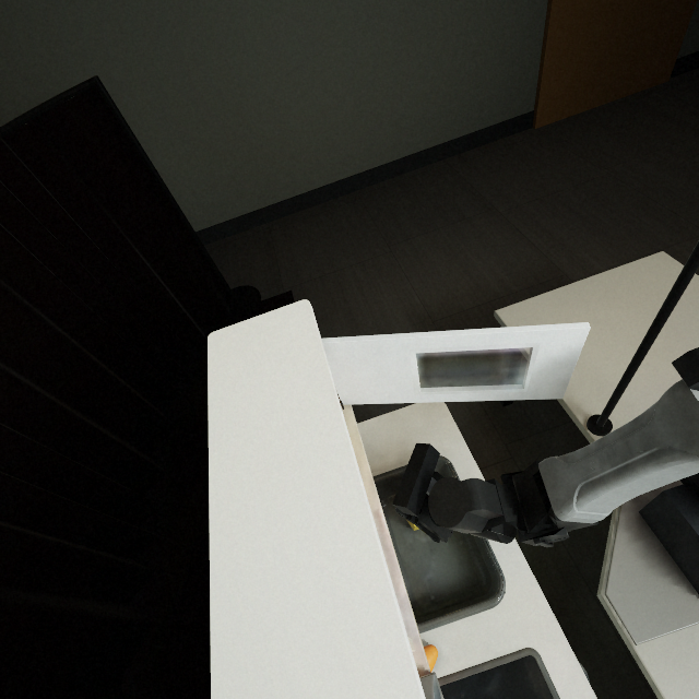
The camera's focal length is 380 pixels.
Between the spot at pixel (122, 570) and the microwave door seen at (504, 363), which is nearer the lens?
Closer: the microwave door seen at (504, 363)
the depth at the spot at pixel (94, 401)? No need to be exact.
That's 50 inches.
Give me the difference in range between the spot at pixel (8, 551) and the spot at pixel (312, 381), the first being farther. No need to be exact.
Estimated 19 inches.
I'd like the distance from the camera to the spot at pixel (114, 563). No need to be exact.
I'd say 43 inches.
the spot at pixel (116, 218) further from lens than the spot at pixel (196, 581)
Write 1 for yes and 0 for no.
1
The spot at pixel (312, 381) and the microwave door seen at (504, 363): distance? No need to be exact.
Looks like 8 inches.
